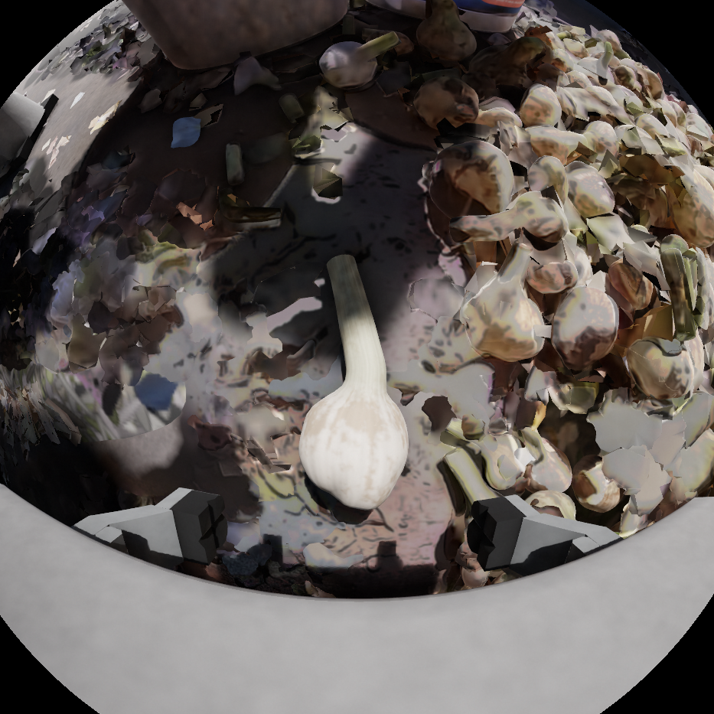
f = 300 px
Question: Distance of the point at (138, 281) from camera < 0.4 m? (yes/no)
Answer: Yes

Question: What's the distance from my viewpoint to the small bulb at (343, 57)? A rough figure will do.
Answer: 17 cm

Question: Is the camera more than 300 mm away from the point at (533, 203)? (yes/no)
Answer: No

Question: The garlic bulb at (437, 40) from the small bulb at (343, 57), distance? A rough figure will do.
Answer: 11 cm

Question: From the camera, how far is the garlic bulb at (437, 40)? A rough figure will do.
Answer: 17 cm

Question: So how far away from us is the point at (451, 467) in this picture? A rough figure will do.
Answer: 20 cm

